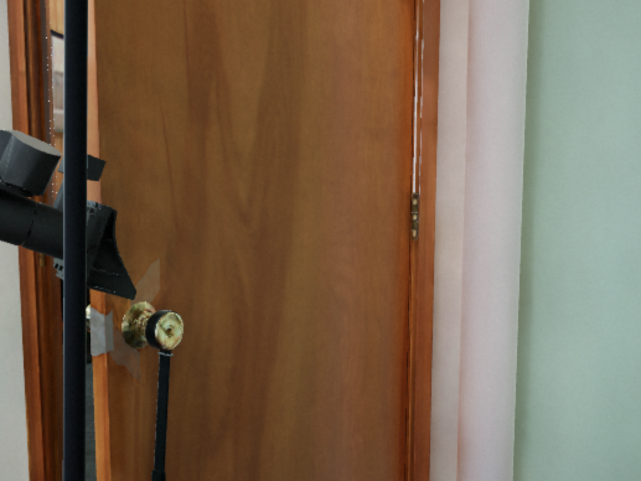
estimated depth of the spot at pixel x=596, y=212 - 154cm.
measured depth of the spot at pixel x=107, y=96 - 97cm.
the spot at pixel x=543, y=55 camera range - 159cm.
